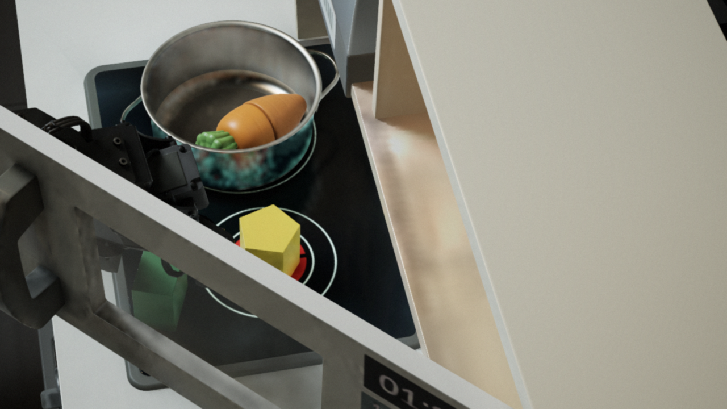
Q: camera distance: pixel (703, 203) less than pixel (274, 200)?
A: Yes
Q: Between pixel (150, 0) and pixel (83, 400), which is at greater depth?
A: Pixel (150, 0)
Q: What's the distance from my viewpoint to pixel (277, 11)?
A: Approximately 1240 mm
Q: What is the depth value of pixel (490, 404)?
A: Approximately 575 mm
